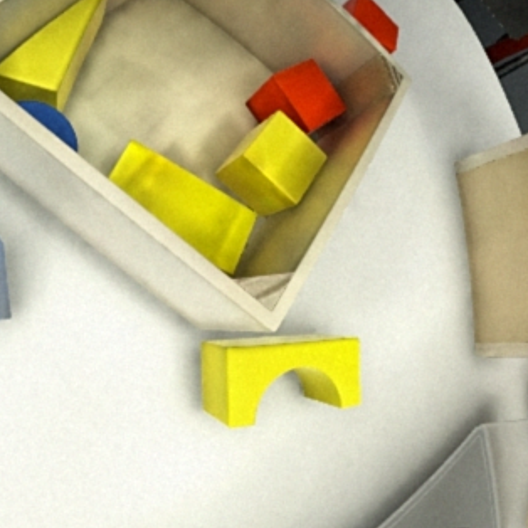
In reality, the yellow cube @ (274, 148) is 40 mm wide.
